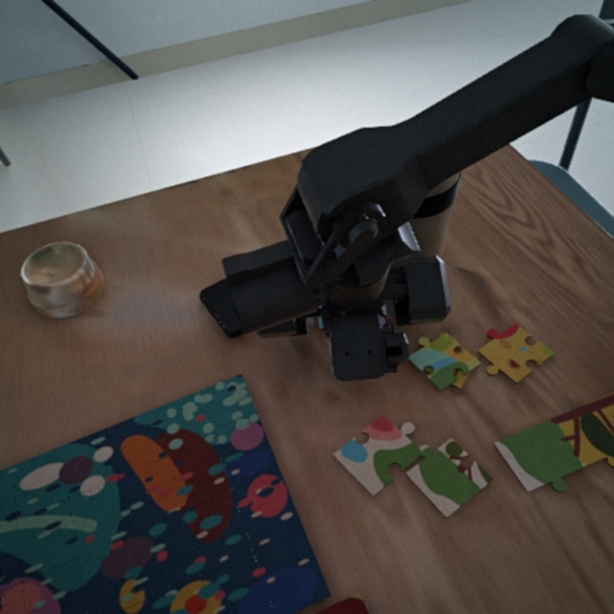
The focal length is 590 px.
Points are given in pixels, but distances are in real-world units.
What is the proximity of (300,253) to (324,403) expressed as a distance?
21.4cm

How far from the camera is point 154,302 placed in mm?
692

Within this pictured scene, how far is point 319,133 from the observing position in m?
2.162

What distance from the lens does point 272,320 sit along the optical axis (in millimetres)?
453

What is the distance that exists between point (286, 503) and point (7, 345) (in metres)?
0.374

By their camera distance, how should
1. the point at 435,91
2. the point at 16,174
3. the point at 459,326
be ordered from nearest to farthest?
the point at 459,326
the point at 16,174
the point at 435,91

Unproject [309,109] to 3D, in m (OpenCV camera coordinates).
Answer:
(0.012, -0.761, 2.268)

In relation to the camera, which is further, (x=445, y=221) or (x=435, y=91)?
(x=435, y=91)

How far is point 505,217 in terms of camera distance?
0.743m

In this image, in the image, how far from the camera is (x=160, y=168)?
2095mm

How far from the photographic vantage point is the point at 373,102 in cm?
226.9

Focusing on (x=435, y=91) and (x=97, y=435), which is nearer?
(x=97, y=435)

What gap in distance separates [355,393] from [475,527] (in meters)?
0.166

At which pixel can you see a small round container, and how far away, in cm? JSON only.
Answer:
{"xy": [53, 293], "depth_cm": 65.9}

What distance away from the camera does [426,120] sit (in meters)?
0.398

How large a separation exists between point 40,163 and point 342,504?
205.4 centimetres

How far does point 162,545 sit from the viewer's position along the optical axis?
1.666 ft

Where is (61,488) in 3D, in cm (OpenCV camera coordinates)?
(-22.8, 16.9, 54.7)
